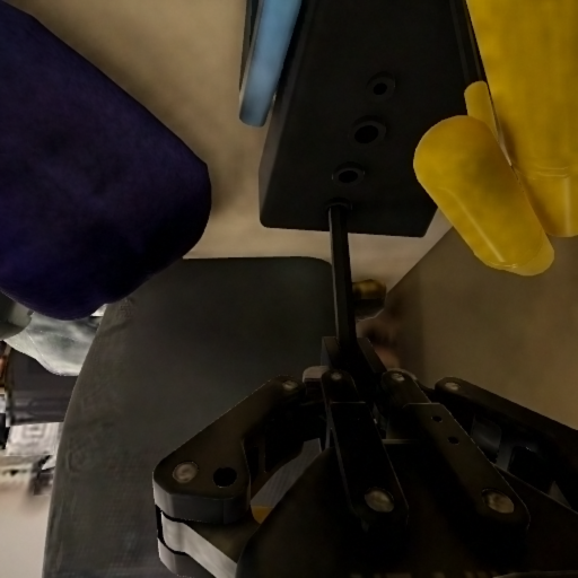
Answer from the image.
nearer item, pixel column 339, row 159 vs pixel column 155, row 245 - pixel column 339, row 159
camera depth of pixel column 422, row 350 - 0.358m
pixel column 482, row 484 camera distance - 0.075m
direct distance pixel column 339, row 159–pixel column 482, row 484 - 0.137m
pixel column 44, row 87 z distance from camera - 0.129m
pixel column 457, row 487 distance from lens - 0.076m
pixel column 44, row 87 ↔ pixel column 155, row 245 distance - 0.085m
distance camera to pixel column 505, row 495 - 0.073m
